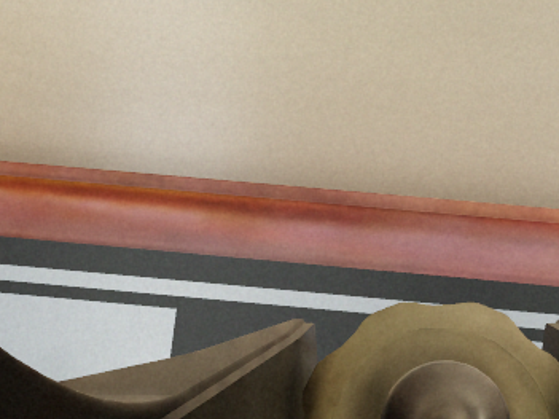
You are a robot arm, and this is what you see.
farther from viewpoint point (341, 125) vs point (357, 375) ... point (341, 125)
point (375, 171) distance from point (357, 375) ... 158 mm
proximity winner point (8, 117) vs point (97, 365) ... point (97, 365)
point (250, 298)-point (292, 3) closer to camera ... point (250, 298)
point (375, 171) distance from viewpoint ... 252 mm
distance between point (8, 117) and point (250, 298) ... 79 mm
